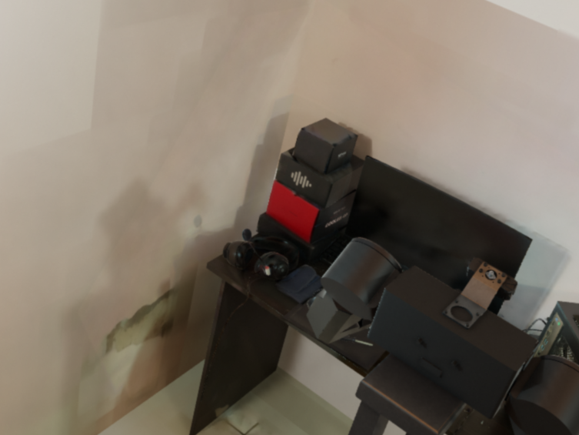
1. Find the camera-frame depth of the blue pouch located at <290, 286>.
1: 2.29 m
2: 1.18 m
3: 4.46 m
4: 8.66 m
1: 2.29 m
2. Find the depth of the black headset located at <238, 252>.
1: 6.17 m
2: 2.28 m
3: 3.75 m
2: 2.28 m
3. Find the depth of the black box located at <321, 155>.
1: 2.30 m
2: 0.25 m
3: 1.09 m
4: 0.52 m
1: 2.30 m
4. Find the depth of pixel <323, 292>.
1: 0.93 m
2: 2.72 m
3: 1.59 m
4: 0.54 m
3: 1.59 m
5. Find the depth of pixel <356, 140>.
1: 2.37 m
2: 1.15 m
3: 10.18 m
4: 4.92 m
1: 2.37 m
